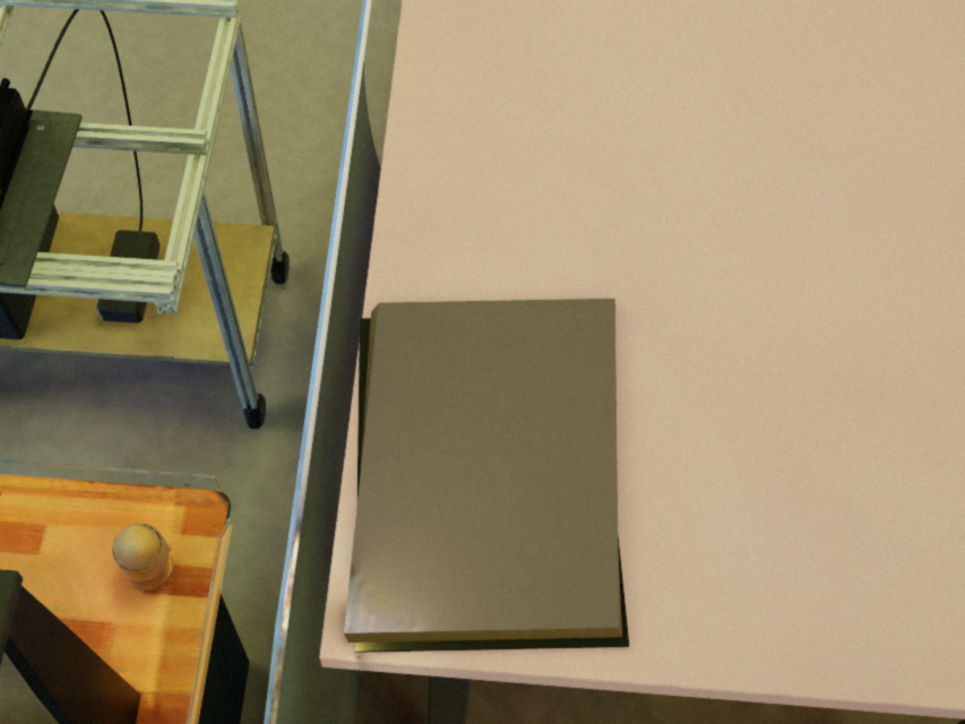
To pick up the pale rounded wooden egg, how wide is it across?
About 41 mm.
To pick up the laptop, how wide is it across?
About 212 mm.
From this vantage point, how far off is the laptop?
966 mm.
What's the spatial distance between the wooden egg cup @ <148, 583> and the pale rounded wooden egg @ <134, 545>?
It comes to 71 mm.
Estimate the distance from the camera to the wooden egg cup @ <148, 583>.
1111 mm, roughly.
